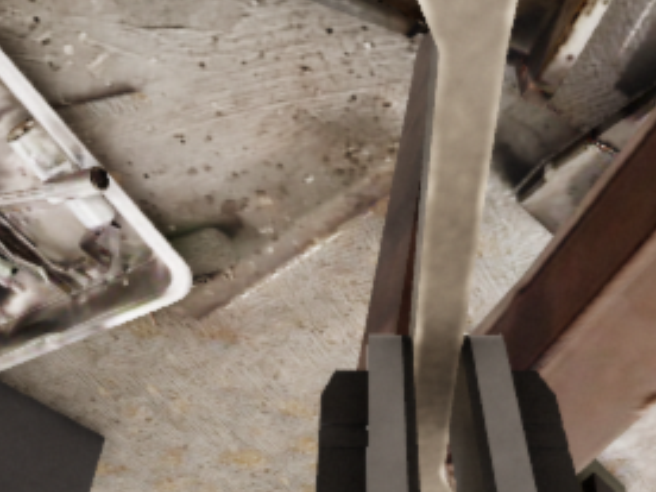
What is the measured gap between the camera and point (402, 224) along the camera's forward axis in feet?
1.12

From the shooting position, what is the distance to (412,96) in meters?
0.46

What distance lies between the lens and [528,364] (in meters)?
0.18

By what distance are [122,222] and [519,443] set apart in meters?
0.58

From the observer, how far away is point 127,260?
0.68m

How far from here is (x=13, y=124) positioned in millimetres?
607

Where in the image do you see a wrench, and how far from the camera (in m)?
(459,10), 0.088 m

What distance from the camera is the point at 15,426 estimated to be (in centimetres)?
77.1

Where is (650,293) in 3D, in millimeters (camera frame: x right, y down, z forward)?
(63, 10, 162)

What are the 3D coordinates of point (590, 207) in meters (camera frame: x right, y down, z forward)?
(0.056, -0.008, 0.177)

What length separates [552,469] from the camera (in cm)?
11.1

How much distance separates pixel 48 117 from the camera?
56.8 cm
